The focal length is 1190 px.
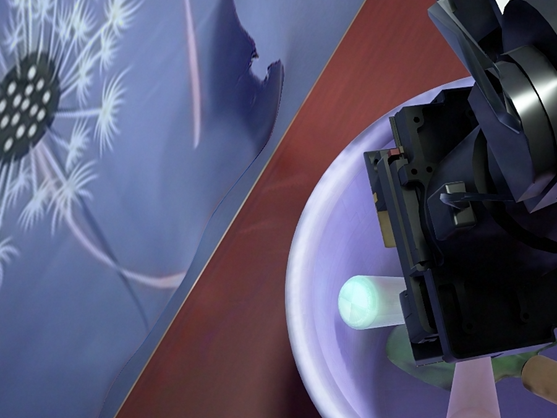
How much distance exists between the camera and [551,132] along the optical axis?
282 mm

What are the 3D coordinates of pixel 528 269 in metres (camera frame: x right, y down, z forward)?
(0.087, 0.021, 0.415)

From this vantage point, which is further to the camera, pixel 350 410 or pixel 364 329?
pixel 364 329

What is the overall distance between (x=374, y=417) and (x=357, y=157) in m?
0.176

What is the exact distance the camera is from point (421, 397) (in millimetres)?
669

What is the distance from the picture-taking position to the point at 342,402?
0.496 metres

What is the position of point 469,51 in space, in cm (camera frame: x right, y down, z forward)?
(4.7, -3.9, 29.2)

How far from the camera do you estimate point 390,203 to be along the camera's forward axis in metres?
0.456

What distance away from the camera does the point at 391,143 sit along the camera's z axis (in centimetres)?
54.4

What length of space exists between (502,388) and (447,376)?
2.82 inches

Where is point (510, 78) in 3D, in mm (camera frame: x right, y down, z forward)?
(55, -31, 285)

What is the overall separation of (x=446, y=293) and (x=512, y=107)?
0.532 ft

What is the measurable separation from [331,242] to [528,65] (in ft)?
0.872

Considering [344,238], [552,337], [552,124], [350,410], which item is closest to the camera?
[552,124]

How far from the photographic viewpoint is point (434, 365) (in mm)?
622

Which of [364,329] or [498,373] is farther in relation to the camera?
[364,329]

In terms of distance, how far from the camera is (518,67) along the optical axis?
0.288 m

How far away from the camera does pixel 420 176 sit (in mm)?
443

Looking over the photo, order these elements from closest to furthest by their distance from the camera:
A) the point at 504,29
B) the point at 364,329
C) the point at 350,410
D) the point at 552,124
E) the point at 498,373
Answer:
the point at 552,124
the point at 504,29
the point at 350,410
the point at 498,373
the point at 364,329

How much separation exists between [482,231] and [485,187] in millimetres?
16

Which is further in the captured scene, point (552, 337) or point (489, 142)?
point (552, 337)

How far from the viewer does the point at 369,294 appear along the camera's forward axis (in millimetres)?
529

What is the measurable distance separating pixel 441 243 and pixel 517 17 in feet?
0.488
